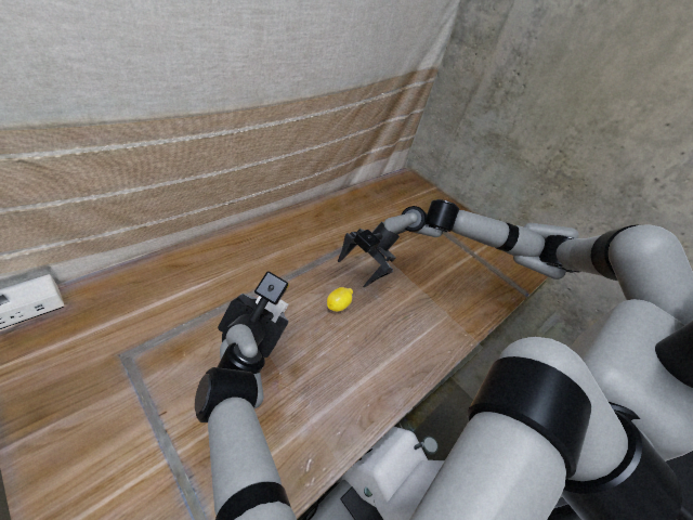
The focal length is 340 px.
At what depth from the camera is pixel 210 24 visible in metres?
0.68

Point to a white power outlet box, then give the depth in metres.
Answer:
[22, 304], 0.722 metres

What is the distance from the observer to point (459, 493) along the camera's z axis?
0.24 m

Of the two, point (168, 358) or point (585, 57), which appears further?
point (585, 57)

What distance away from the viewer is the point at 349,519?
46.03 inches

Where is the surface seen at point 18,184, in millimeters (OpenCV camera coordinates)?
(-616, -141, 643)

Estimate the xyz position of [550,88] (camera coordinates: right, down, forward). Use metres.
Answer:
(0.630, -0.529, 1.055)

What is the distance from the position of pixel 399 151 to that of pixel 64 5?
1111 mm

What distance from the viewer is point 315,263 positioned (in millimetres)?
1033

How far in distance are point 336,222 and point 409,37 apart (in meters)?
0.62

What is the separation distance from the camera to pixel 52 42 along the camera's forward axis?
55.2 centimetres

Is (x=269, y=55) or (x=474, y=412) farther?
(x=269, y=55)

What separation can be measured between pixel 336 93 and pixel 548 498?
3.382 ft

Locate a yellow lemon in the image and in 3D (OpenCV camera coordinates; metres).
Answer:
[339, 296], at (-0.018, 0.094, 0.890)

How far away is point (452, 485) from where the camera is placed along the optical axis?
25.2 centimetres

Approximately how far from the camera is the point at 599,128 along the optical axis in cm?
100.0

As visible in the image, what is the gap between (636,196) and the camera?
991 millimetres

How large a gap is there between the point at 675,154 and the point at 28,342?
5.272 feet

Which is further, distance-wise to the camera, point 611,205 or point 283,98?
point 611,205
